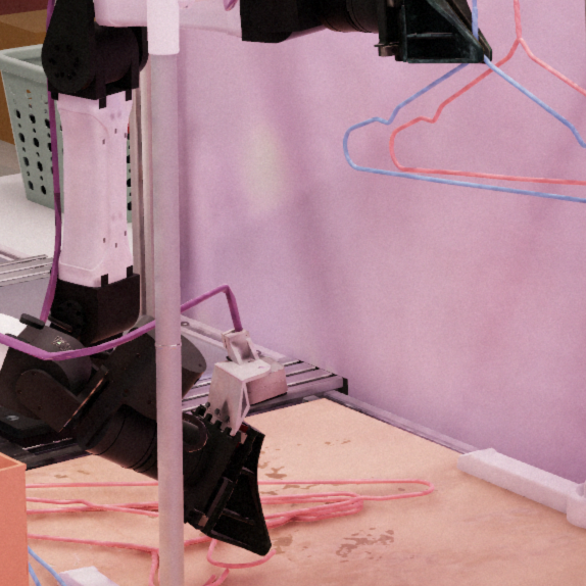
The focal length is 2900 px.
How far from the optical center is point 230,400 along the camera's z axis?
2505 mm

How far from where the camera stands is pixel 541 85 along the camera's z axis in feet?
9.084

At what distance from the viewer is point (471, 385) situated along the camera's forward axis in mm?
2943

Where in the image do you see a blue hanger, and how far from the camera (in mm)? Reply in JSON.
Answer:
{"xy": [439, 181], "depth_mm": 2590}

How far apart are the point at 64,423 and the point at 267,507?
1.162ft

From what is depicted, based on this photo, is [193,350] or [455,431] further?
[455,431]

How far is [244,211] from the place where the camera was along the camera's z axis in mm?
3216

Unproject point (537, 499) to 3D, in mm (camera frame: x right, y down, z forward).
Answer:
(231, 195, 2749)

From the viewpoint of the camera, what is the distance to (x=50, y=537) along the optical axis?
8.701ft

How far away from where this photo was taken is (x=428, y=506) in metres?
2.743

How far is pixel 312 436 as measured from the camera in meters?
2.942

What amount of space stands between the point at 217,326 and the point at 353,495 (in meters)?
0.588

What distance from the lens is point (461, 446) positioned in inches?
115.31

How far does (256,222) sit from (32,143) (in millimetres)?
825

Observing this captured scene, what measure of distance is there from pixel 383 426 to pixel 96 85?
1.530 feet

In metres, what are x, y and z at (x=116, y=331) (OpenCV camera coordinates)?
(-0.178, 0.039, 2.931)
